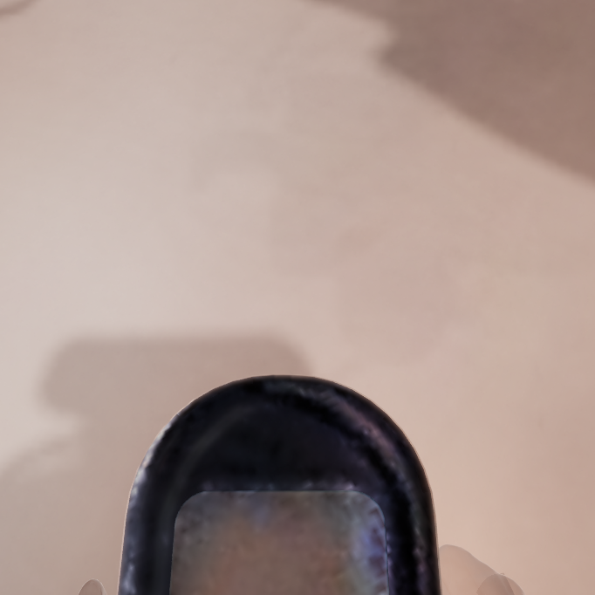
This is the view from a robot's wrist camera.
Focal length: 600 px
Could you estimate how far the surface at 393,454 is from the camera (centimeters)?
roughly 7 cm

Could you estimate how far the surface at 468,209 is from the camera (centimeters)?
roughly 22 cm

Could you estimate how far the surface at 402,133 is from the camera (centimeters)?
roughly 24 cm

